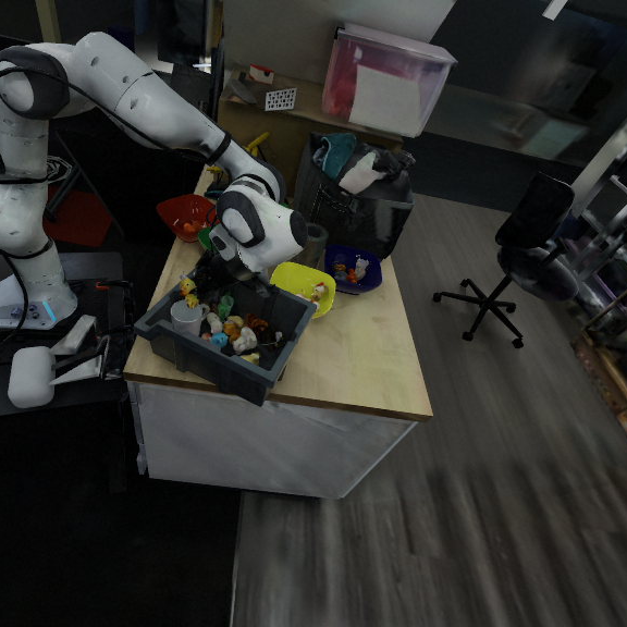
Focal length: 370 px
Let's figure out how wide the translucent container is.
A. 0.69 m B. 1.11 m C. 0.43 m
C

What distance is the white rounded box at (25, 372) from the camera at?
A. 0.90 m B. 0.50 m
A

So how far away from us is the blue bowl at (339, 254) in this picture?
A. 0.59 m B. 1.34 m C. 0.89 m D. 0.39 m
B

